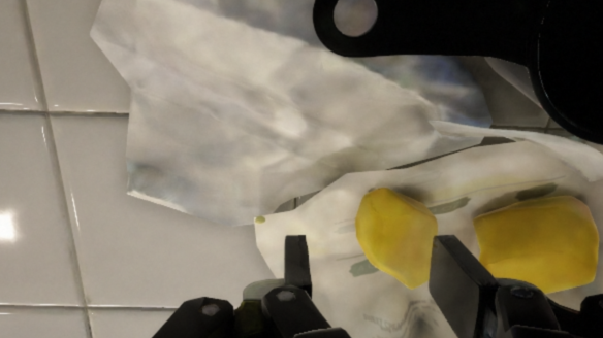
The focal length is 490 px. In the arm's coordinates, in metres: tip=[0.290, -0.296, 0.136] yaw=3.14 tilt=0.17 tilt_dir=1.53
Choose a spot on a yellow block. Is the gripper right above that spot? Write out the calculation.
Yellow block: pixel (390, 234)
Going straight down, the gripper lands at: (347, 190)
Error right in the image ≈ 0.018 m
Error up in the image ≈ -0.014 m
Image right, in the arm's axes = (cos(yaw), sin(yaw)) = (cos(3.14), sin(3.14)) = (-1.000, 0.002)
Image up, in the arm's axes = (-sin(yaw), cos(yaw)) = (-0.002, -1.000)
Move = error right · image right + error up · image up = 0.018 · (-1.000, 0.002) + (-0.014) · (-0.002, -1.000) = (-0.018, 0.014) m
Target = tip + move = (0.290, -0.296) + (-0.018, 0.014) = (0.272, -0.282) m
Length of the move = √((-0.018)² + 0.014²) = 0.023 m
Lined up (within 0.02 m)? 0.023 ≥ 0.02, so no
